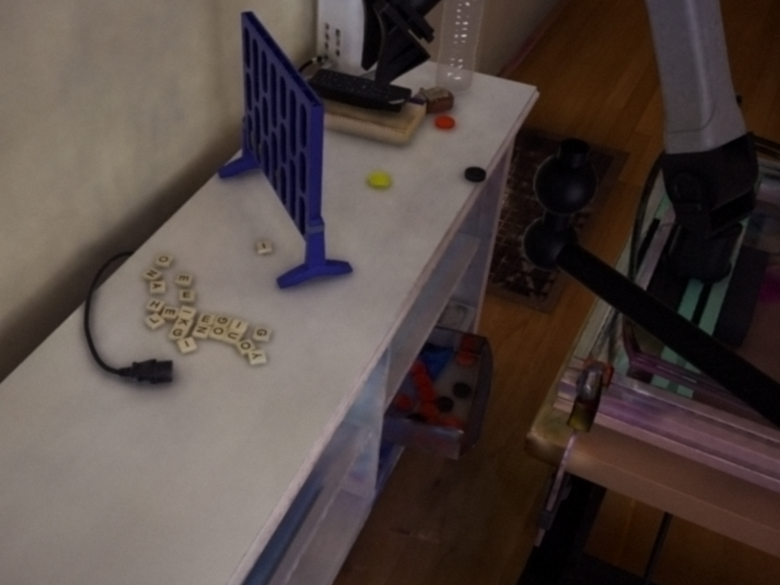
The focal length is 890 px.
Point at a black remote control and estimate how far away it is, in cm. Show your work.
Location: (394, 101)
Edge pixels: (309, 80), (406, 103)
Size in the image = sqrt((406 - 309)^2 + (103 - 80)^2) = 100 px
Actual size: about 16.4 cm
Distance = focal length * actual size / size in the image = 890 * 16.4 / 100 = 146.0 cm
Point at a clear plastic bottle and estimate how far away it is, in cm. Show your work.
Location: (452, 78)
Edge pixels: (440, 36), (477, 41)
Size in the image = sqrt((477 - 440)^2 + (41 - 36)^2) = 37 px
Actual size: about 6.1 cm
Distance = focal length * actual size / size in the image = 890 * 6.1 / 37 = 146.7 cm
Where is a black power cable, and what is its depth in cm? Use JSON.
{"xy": [151, 374], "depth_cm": 99.9}
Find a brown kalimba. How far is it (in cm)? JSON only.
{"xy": [442, 103], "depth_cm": 146.1}
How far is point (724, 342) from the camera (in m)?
0.937
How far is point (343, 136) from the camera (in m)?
1.413
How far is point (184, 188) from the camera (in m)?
1.382
